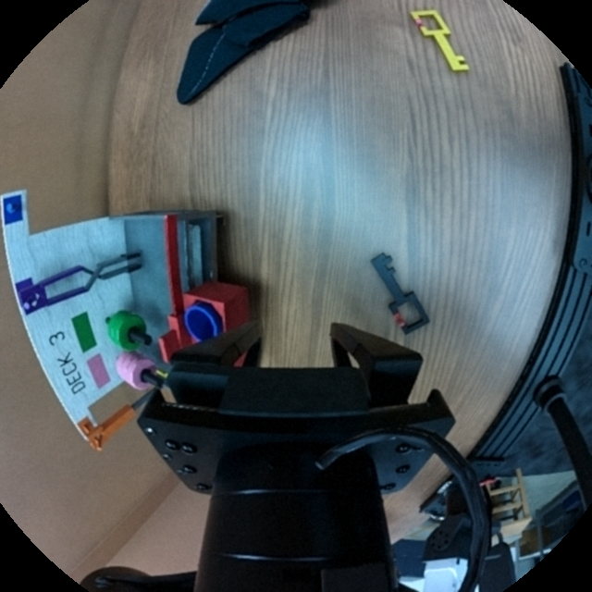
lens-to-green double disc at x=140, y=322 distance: 0.262 meters
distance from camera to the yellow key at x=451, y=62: 0.134 meters
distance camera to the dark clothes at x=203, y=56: 0.214 meters
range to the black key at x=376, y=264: 0.244 meters
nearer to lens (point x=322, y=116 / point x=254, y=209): Point x=322, y=116
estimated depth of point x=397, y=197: 0.220 meters
